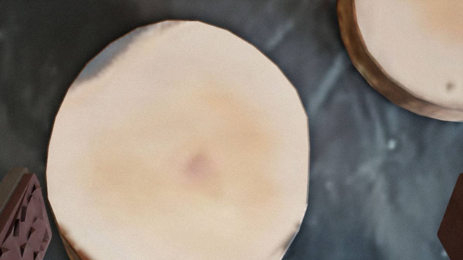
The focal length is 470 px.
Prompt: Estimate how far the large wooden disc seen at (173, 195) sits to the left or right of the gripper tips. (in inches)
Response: 0.8 inches to the left

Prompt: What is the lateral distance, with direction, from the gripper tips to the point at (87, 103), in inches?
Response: 1.8 inches to the left

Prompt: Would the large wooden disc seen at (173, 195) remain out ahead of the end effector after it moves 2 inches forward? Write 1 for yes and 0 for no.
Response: 0

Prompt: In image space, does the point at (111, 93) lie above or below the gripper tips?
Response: above

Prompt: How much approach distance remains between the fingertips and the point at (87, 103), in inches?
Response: roughly 1.6 inches

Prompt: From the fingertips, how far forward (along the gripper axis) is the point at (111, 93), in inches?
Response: roughly 1.7 inches

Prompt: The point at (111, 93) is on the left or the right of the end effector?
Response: left

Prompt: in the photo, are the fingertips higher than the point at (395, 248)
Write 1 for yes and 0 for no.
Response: 1

